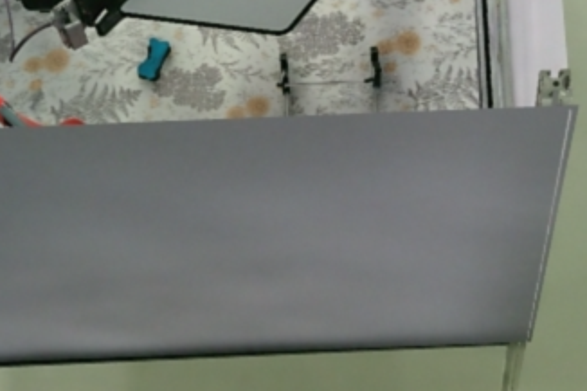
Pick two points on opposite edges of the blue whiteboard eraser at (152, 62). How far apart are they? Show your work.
Actual size: about 7.2 cm
Opposite edges: (145, 79), (162, 41)
Size in the image = sqrt((162 - 145)^2 + (79 - 41)^2) = 42 px
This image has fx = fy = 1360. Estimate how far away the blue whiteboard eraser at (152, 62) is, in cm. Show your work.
Depth = focal length * actual size / size in the image = 1360 * 7.2 / 42 = 233.1 cm
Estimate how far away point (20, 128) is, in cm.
131.2
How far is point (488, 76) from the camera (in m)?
2.487
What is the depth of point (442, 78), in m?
2.341
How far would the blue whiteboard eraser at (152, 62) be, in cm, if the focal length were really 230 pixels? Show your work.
Depth = focal length * actual size / size in the image = 230 * 7.2 / 42 = 39.4 cm
